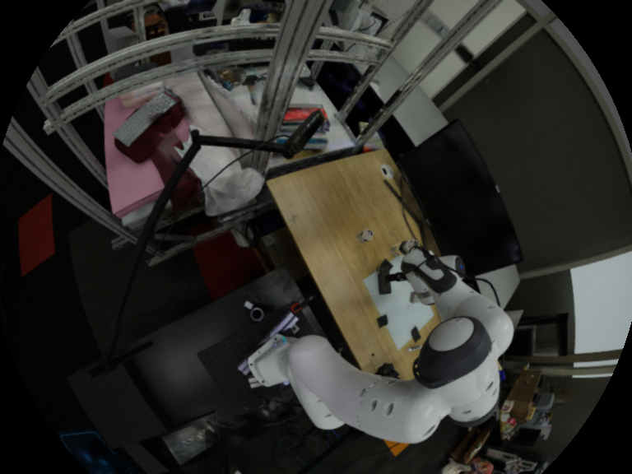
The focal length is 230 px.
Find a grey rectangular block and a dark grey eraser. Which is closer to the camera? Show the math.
Grey rectangular block: at (133, 132), depth ≈ 60.0 cm
Dark grey eraser: at (383, 284), depth ≈ 95.0 cm
Comparison: 60.0 < 95.0
Closer to the camera: grey rectangular block
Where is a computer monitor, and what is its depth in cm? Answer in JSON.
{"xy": [461, 188], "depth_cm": 89.5}
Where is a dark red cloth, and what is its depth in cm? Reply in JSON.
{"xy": [155, 137], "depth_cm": 66.8}
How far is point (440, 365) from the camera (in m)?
0.22
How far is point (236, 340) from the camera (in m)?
0.75
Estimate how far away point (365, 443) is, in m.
1.41
